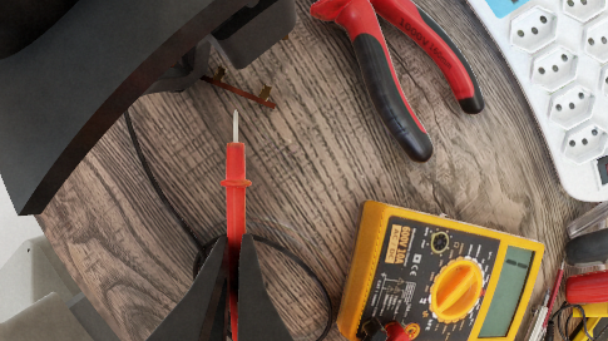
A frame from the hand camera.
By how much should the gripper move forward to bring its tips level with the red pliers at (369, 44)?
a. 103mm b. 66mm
b
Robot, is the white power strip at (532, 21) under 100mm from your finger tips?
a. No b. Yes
a
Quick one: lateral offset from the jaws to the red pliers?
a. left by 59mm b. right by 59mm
b
